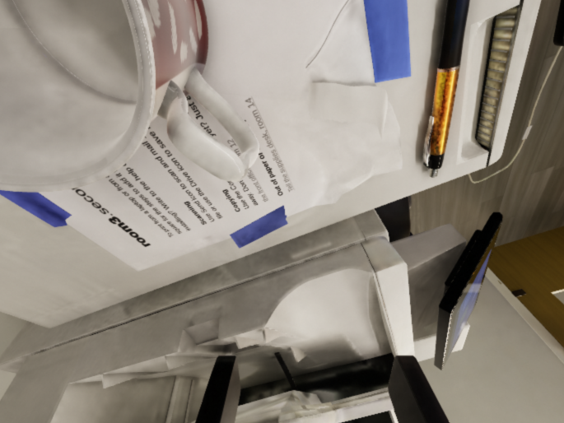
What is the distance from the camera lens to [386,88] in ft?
0.493

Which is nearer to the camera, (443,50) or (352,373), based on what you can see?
(443,50)

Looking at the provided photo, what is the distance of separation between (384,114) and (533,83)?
5.434 ft

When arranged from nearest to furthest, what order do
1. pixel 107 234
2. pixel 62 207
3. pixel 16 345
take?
1. pixel 62 207
2. pixel 107 234
3. pixel 16 345

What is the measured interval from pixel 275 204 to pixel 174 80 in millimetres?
130

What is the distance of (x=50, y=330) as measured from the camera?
1.082 feet

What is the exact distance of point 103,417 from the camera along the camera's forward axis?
0.273m

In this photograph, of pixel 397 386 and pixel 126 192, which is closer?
pixel 397 386

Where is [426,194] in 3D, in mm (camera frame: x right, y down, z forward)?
(1019, -123, 1520)

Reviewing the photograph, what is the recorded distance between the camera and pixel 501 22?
0.463 ft

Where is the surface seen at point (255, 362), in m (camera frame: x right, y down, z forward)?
(-0.044, 0.260, 0.395)

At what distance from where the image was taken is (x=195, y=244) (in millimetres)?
230

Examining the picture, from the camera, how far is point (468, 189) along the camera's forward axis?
1519 millimetres

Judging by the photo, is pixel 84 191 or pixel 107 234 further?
pixel 107 234

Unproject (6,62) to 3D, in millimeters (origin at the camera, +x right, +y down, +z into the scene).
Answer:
(-117, -64, 101)

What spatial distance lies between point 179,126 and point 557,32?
62.0 centimetres

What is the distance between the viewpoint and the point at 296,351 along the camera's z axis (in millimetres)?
354

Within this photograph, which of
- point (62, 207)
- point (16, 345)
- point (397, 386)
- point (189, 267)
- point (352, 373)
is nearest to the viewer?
point (397, 386)

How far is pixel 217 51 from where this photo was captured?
13.1cm

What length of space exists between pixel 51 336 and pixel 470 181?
201.2 cm

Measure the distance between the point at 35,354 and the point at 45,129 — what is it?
1.232 feet

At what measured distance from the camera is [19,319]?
0.430 m

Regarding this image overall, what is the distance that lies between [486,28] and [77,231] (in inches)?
14.05
